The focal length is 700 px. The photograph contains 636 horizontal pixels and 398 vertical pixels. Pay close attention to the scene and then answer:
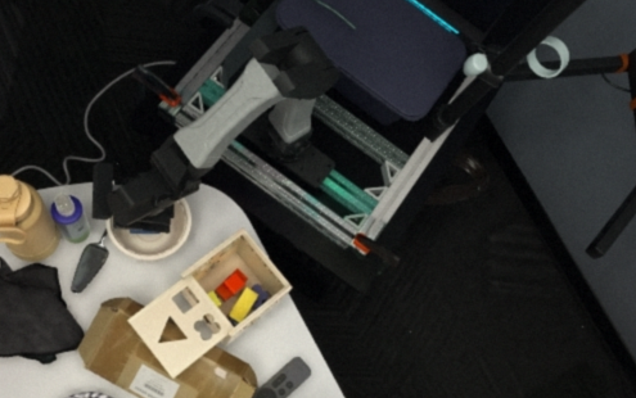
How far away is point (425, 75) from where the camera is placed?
4.526 feet

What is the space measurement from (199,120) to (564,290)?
5.471 ft

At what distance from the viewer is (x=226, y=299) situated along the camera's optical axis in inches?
51.15

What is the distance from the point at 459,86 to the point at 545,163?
0.739 meters

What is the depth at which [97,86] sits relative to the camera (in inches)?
86.93

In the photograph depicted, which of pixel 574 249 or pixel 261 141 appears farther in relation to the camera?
pixel 574 249

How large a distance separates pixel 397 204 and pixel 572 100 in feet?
2.718

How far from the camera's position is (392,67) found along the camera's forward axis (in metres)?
1.370

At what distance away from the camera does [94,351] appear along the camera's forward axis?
1.200 m

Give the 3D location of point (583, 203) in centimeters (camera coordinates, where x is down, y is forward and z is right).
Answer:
(1.4, 210.9, 80.1)

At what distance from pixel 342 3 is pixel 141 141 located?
100.9 centimetres

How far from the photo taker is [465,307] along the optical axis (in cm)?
222.0

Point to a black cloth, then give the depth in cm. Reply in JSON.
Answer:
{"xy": [35, 298], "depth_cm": 123.3}

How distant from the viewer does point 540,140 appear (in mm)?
2171

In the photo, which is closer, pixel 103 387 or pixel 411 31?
pixel 103 387

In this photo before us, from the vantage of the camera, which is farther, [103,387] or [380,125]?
[380,125]

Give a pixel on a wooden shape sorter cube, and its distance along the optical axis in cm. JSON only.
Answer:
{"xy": [152, 325], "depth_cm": 116.7}

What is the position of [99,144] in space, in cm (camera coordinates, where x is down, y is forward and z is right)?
(-16.6, 214.3, -66.7)

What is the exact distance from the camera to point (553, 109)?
2063 mm
